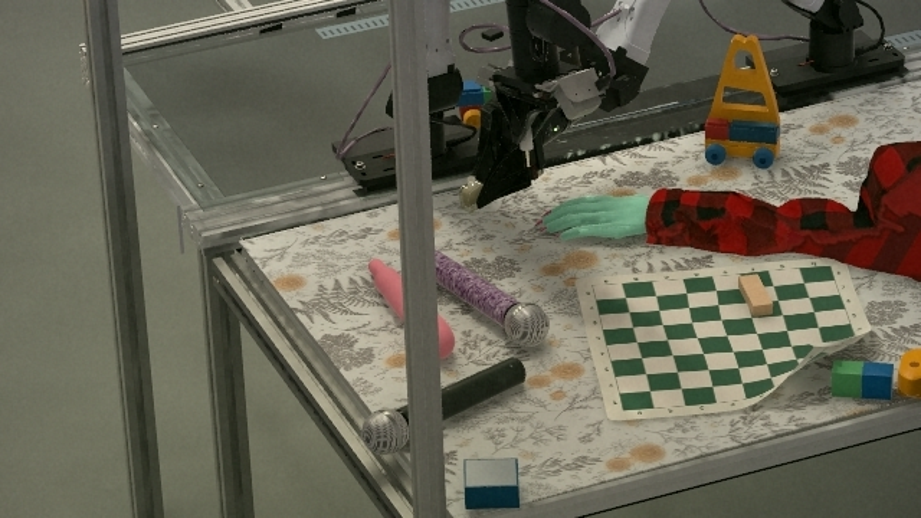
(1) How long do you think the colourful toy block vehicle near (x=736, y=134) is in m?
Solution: 0.17 meters.
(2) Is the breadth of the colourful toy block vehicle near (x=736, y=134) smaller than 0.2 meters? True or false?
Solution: True.
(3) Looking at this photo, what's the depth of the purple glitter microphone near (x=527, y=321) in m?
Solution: 4.29 meters.
